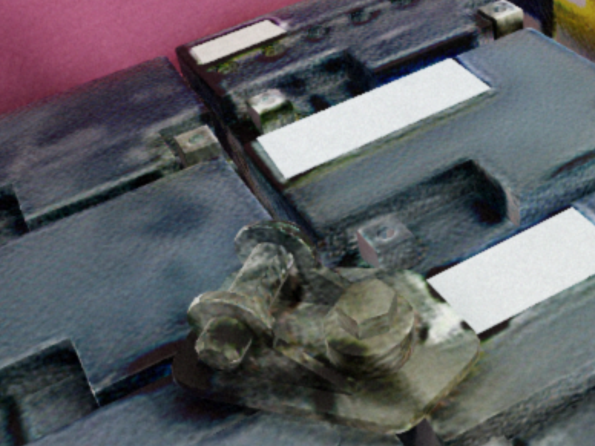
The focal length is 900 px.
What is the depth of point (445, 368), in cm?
18.5
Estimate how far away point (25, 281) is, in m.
0.225
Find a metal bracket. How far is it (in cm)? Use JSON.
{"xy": [330, 319], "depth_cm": 18.7}
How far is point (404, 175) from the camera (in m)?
0.241
